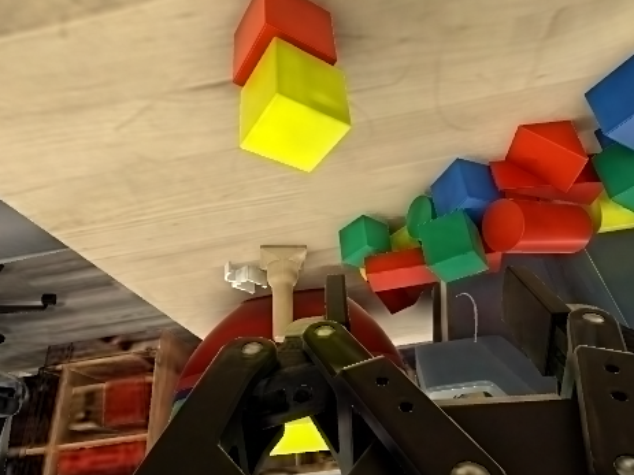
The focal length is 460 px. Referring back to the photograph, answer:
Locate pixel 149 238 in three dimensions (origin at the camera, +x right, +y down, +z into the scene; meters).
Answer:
(-0.116, 0.001, 0.324)

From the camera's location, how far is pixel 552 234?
248 mm

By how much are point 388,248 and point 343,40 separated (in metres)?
0.153

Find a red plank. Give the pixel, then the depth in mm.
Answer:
[407,264], 295 mm

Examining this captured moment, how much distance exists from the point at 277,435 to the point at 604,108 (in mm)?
217

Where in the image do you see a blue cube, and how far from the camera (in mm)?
(459, 192), 262 mm

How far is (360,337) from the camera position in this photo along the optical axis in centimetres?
34.6

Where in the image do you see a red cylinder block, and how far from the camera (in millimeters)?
(515,236), 242 millimeters

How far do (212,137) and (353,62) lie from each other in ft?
0.276

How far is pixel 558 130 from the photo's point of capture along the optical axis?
9.61 inches

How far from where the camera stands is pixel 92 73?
20.7 centimetres

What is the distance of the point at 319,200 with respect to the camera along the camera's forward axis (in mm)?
298

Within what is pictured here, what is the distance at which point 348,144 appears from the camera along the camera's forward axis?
0.255m

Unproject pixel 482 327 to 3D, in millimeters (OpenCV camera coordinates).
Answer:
(112, 61, 299)

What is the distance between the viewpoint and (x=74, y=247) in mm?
327

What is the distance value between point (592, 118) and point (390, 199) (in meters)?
0.124

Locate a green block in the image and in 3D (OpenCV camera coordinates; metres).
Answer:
(455, 234), at (0.080, -0.001, 0.258)

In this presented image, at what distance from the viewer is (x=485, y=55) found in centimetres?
20.9

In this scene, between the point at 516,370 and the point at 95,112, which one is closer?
the point at 95,112

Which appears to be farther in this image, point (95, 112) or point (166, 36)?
point (95, 112)

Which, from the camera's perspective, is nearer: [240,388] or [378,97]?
[240,388]
